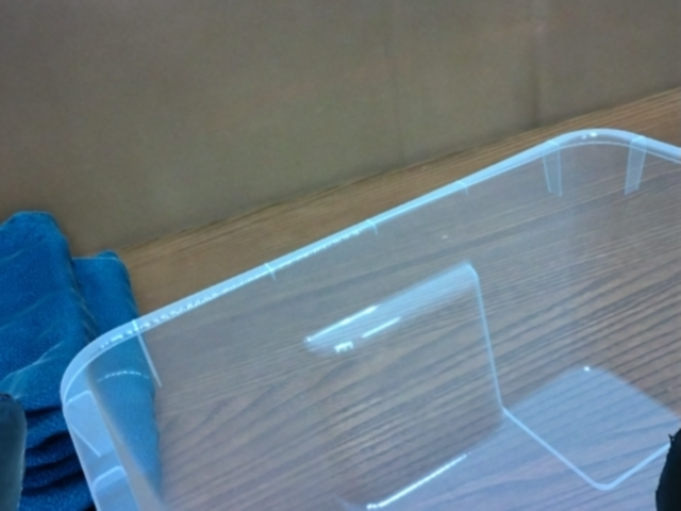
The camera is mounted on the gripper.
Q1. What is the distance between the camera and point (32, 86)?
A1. 543 millimetres

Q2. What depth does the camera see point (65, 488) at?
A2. 349 millimetres

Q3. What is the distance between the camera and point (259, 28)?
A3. 572 millimetres

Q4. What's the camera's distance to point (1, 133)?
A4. 552 millimetres

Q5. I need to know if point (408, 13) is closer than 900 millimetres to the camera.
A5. Yes

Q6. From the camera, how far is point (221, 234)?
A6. 615 millimetres

